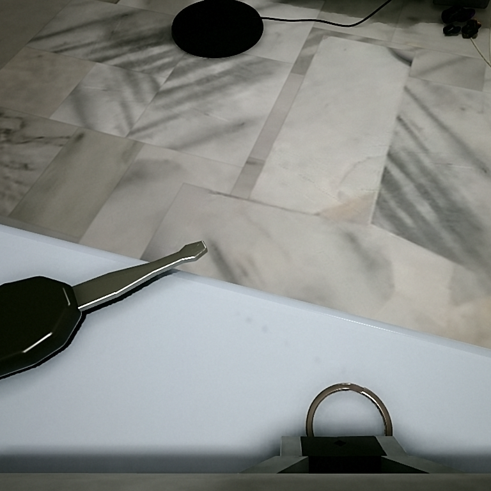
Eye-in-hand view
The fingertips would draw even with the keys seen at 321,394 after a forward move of 0.015 m.
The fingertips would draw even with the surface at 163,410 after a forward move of 0.016 m.
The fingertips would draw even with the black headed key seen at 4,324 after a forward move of 0.017 m.
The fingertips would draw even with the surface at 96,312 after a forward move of 0.030 m.
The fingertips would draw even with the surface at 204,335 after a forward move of 0.026 m.
